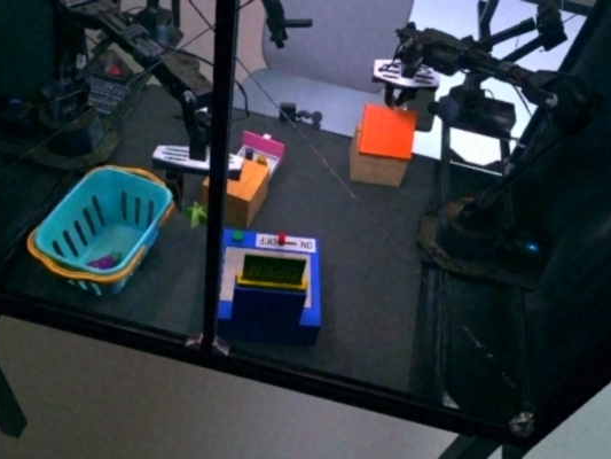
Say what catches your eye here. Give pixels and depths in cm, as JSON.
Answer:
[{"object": "green toy", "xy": [193, 215], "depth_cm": 99.9}, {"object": "sign", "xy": [268, 269], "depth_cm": 91.9}, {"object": "teal basket", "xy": [99, 281], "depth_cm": 95.3}, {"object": "scanner", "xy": [287, 325], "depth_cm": 101.9}]

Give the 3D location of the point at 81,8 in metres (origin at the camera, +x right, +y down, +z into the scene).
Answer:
(-0.377, -0.372, 0.942)

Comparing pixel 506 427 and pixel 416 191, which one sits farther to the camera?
pixel 416 191

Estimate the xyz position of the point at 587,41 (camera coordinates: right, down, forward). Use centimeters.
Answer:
(63.4, -42.2, 126.5)

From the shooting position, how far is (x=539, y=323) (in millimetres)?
1109

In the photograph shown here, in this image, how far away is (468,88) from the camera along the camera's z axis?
156.2 cm

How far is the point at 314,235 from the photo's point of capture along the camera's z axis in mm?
1270

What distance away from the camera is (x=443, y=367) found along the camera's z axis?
1075mm

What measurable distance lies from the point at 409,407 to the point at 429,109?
0.960 m

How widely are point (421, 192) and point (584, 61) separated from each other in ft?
1.508

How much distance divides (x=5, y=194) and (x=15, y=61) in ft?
1.146

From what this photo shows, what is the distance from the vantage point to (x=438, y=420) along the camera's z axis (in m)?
1.021

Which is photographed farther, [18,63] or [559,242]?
[18,63]

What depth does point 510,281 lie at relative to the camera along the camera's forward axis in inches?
48.90

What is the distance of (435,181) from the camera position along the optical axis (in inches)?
57.74

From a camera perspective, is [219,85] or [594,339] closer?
[219,85]

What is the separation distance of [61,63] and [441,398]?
988 mm

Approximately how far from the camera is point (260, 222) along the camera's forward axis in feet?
4.171
